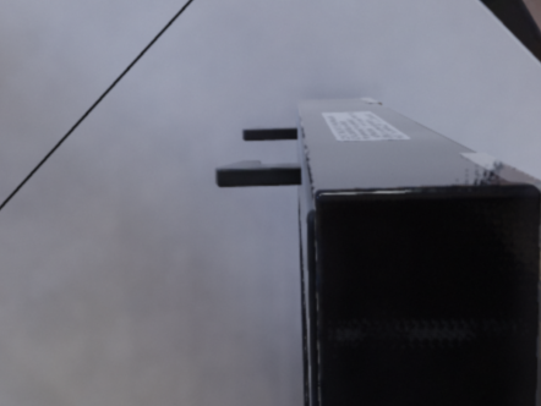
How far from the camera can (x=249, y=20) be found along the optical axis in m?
0.408

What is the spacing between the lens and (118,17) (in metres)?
0.410

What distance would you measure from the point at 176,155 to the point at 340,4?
0.107 metres

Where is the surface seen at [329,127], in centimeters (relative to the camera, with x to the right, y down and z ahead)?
(1.6, -2.0, 22.9)

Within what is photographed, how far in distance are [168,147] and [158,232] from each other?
43mm

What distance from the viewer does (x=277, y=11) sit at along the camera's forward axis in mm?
407

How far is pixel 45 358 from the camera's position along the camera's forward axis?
1.442 feet

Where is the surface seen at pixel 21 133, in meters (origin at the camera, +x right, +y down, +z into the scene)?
(-0.120, -0.033, 0.420)

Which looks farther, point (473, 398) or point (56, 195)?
point (56, 195)

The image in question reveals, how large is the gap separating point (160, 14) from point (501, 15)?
0.663 meters

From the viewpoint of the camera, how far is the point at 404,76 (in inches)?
16.14

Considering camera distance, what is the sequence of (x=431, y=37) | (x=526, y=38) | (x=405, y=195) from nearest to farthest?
(x=405, y=195)
(x=431, y=37)
(x=526, y=38)

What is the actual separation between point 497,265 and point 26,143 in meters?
0.338

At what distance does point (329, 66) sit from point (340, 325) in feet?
0.982

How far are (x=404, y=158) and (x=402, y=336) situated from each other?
0.043 m

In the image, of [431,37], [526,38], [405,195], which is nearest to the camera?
[405,195]

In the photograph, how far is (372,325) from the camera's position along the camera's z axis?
123 millimetres

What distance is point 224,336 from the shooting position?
43.5cm

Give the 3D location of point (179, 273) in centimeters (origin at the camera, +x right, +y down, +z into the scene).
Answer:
(-4.5, 3.5, 43.0)

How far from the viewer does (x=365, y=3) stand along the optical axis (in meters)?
0.405

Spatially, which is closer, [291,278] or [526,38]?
[291,278]

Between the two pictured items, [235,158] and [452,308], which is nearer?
[452,308]

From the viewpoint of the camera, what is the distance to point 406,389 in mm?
125
